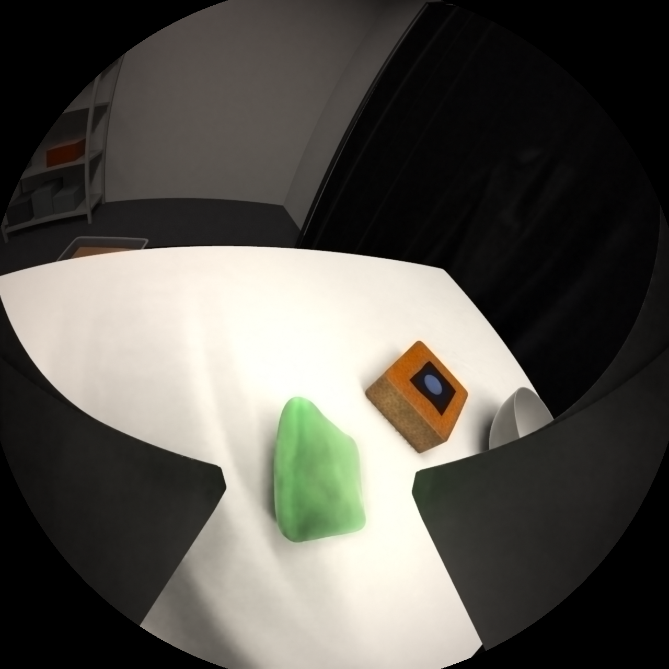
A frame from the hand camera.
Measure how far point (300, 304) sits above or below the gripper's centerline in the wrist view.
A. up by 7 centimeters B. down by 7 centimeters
A
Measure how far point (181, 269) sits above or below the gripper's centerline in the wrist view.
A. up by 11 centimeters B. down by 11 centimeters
A
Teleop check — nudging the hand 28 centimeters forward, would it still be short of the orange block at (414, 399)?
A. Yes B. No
B
